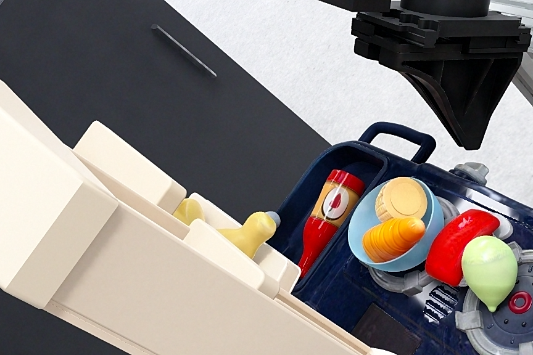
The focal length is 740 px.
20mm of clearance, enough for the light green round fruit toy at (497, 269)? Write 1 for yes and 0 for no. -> 0
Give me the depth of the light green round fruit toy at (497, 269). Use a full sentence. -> From the lens, the light green round fruit toy at (497, 269) is about 452mm away.
